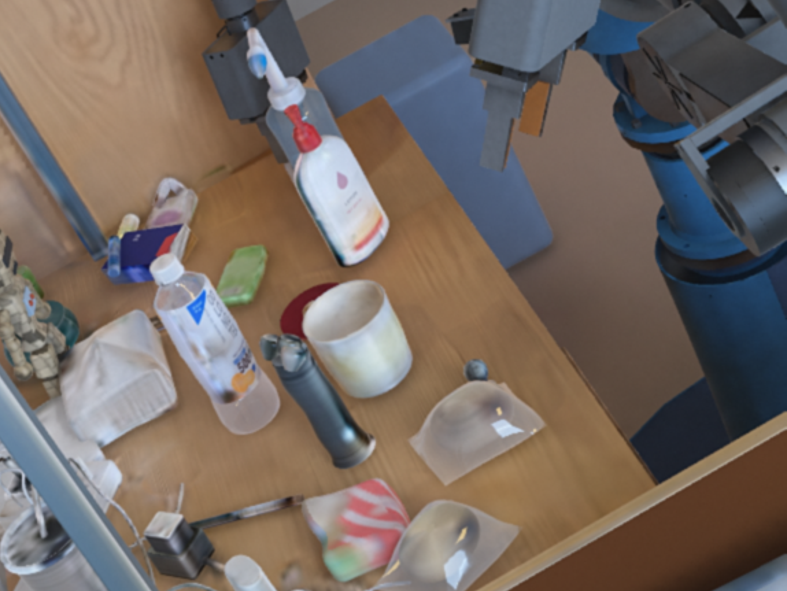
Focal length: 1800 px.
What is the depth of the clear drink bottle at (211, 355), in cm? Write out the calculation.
Physical size ≈ 6.0 cm
Edge pixels: (190, 369), (243, 336)
Apparent size = sqrt((243 - 190)^2 + (369 - 336)^2) = 62 px
Depth = focal length * physical size / apparent size = 1800 * 6.0 / 62 = 174.2 cm
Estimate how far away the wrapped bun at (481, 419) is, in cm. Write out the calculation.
Physical size ≈ 10.1 cm
Edge pixels: (422, 458), (516, 397)
Apparent size = sqrt((516 - 422)^2 + (458 - 397)^2) = 112 px
Depth = focal length * physical size / apparent size = 1800 * 10.1 / 112 = 162.3 cm
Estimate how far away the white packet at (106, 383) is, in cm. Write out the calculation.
Physical size ≈ 12.4 cm
Edge pixels: (64, 406), (164, 353)
Apparent size = sqrt((164 - 64)^2 + (406 - 353)^2) = 113 px
Depth = focal length * physical size / apparent size = 1800 * 12.4 / 113 = 197.5 cm
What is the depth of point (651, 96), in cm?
169.5
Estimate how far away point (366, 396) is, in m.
1.73
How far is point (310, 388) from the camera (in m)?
1.61
